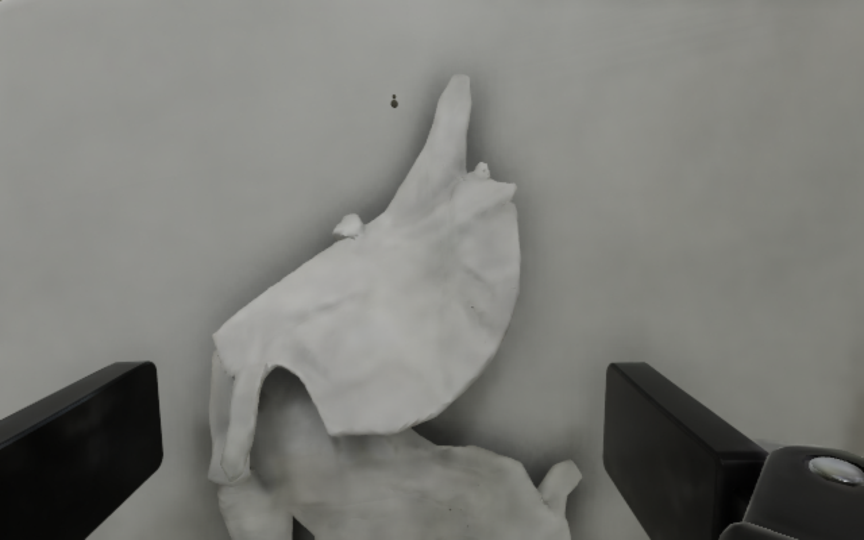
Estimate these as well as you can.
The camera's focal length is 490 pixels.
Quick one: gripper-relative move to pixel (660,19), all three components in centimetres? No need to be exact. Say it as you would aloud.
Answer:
Six centimetres to the right, eight centimetres up, two centimetres forward
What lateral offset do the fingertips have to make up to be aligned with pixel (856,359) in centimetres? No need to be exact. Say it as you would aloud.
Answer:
Twelve centimetres to the right
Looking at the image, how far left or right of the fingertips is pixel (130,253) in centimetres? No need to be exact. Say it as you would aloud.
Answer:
Six centimetres to the left
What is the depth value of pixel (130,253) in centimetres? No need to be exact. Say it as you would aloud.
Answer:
Twelve centimetres
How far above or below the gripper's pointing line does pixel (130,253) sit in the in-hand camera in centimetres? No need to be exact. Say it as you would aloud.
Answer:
Three centimetres up
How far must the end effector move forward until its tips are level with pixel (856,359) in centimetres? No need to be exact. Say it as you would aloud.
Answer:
Two centimetres
